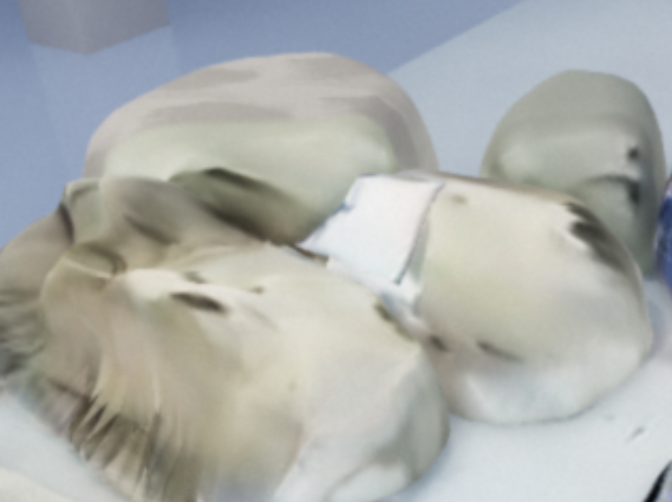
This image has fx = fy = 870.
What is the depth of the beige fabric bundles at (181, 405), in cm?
54.1
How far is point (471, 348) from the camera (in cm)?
53.1
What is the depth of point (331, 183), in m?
0.613
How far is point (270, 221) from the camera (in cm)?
60.5
